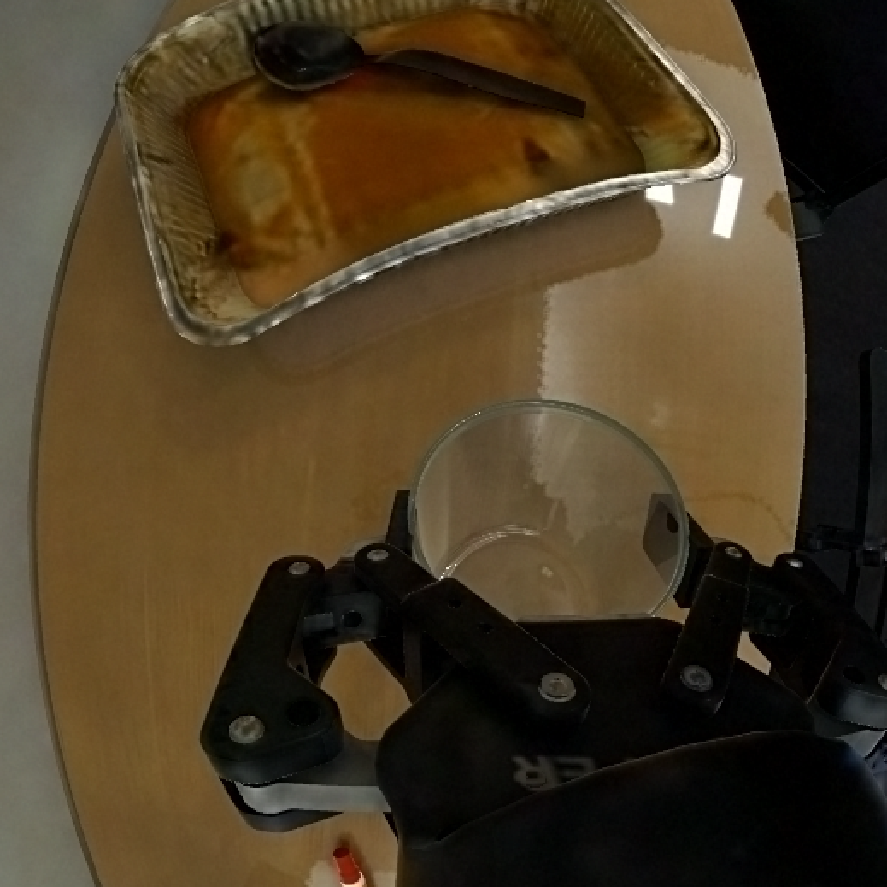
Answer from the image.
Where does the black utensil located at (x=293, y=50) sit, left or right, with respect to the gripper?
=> Left!
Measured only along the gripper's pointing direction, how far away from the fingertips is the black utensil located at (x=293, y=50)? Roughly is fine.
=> 19 centimetres forward.
